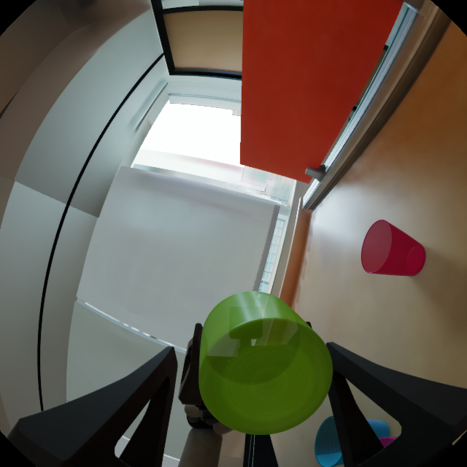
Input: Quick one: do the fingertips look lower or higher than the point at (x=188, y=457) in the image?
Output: Higher
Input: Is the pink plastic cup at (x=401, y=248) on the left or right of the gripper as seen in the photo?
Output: Right
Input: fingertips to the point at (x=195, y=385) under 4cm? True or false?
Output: False
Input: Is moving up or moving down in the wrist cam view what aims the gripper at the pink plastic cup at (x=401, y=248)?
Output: Up
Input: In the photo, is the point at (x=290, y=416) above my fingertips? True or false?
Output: False
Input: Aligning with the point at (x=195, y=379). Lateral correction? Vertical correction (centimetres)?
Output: 3.7cm left, 6.1cm down
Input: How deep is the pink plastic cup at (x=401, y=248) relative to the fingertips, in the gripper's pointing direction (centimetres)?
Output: 12.7cm
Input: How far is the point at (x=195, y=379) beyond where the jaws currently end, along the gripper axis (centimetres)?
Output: 3.0cm
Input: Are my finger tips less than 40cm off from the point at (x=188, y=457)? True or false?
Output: True
